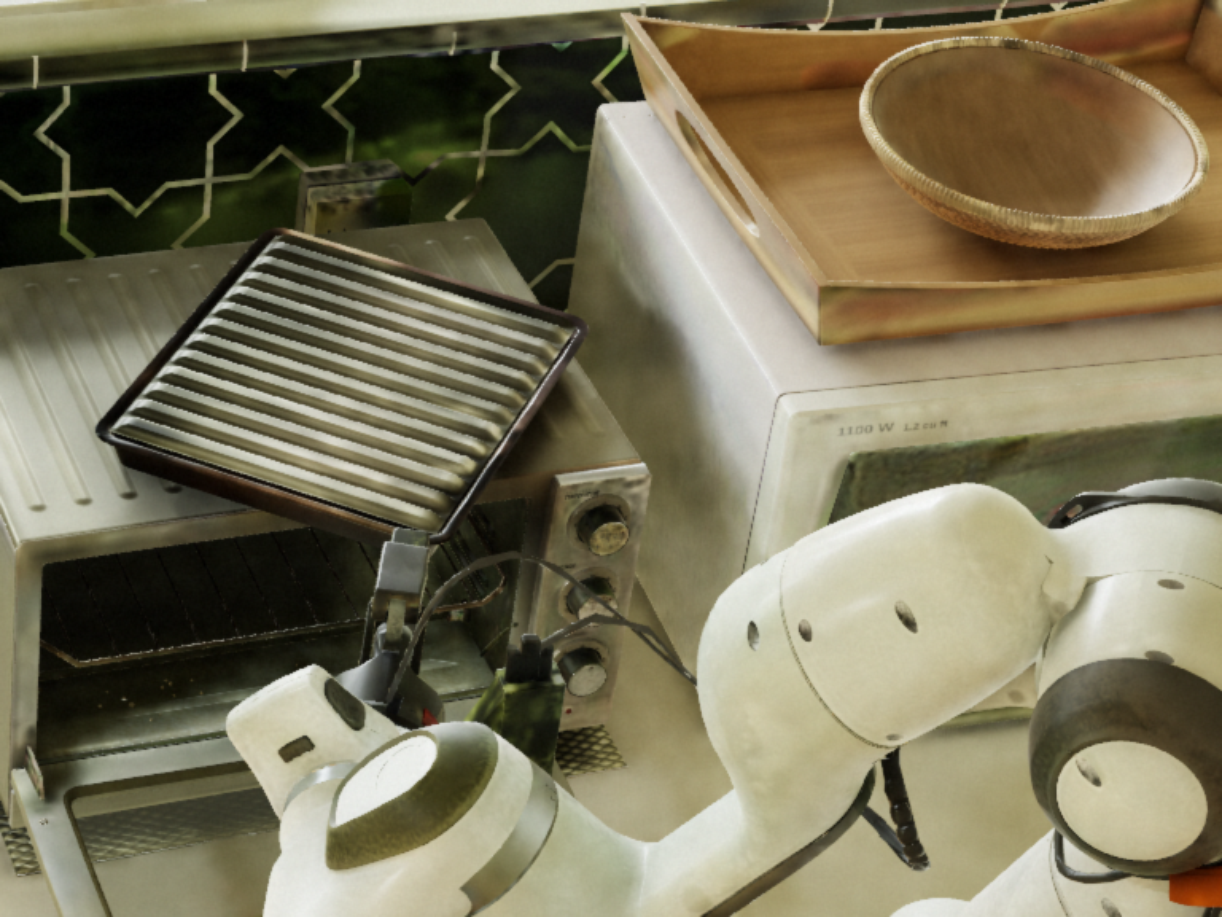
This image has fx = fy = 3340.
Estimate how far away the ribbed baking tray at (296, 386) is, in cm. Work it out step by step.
Physical size ~ 23.9 cm
Edge pixels: (173, 334), (514, 444)
Apparent size = sqrt((514 - 173)**2 + (444 - 334)**2) = 358 px
Distance from the camera = focal length * physical size / apparent size = 3340 * 23.9 / 358 = 223.0 cm
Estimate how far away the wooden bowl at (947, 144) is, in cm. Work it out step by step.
Physical size ~ 24.5 cm
Edge pixels: (859, 104), (1202, 183)
Apparent size = sqrt((1202 - 859)**2 + (183 - 104)**2) = 352 px
Distance from the camera = focal length * physical size / apparent size = 3340 * 24.5 / 352 = 232.5 cm
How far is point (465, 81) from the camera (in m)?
2.489
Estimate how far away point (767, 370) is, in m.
2.192
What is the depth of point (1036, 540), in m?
1.556
